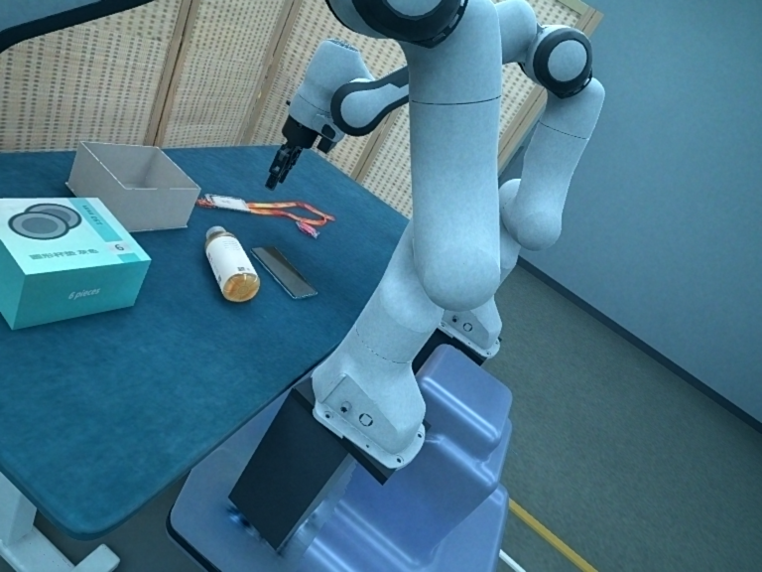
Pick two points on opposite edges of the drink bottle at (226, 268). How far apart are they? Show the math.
True size: about 6.7 cm
Opposite edges: (214, 275), (247, 258)
Size in the image = sqrt((247 - 214)^2 + (275 - 258)^2) = 37 px
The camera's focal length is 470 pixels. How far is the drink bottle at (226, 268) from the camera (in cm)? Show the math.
Depth = focal length * true size / size in the image = 470 * 6.7 / 37 = 85.1 cm
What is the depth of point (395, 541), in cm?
103.8
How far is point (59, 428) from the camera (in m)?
0.544
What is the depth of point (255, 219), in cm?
115.6
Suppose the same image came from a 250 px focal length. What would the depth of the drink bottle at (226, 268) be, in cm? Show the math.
Depth = focal length * true size / size in the image = 250 * 6.7 / 37 = 45.3 cm
